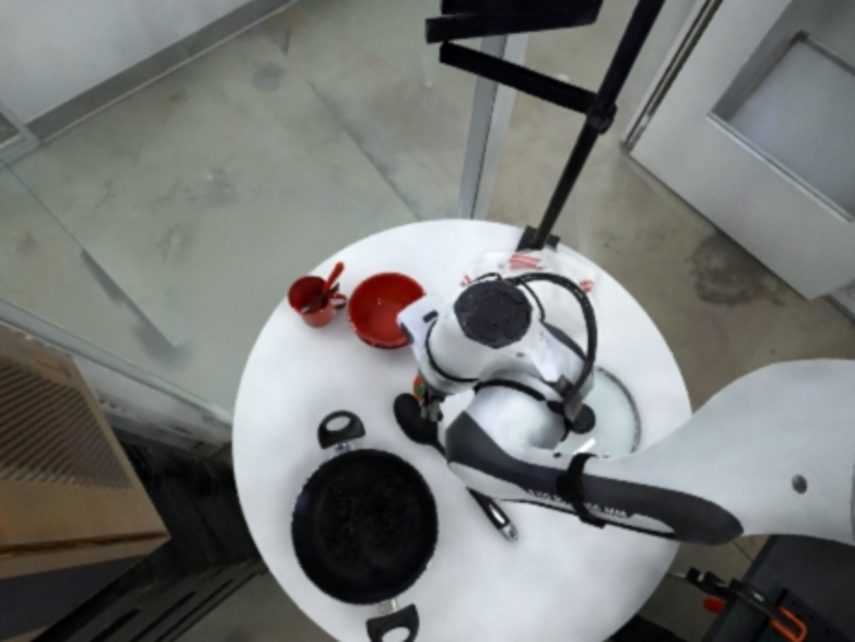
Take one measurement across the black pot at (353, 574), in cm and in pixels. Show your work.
Actual span: about 25.6 cm
Edge pixels: (291, 516), (435, 546)
Span in pixels = sqrt((435 - 291)^2 + (546 - 516)^2) = 147 px
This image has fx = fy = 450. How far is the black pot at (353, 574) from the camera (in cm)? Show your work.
Distance = focal length * actual span / span in pixels = 450 * 25.6 / 147 = 78.4 cm
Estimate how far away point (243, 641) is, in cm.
143.7
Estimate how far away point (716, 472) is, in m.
0.282
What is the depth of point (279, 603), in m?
1.466
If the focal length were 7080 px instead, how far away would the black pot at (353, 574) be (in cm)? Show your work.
Distance = focal length * actual span / span in pixels = 7080 * 25.6 / 147 = 1233.0 cm
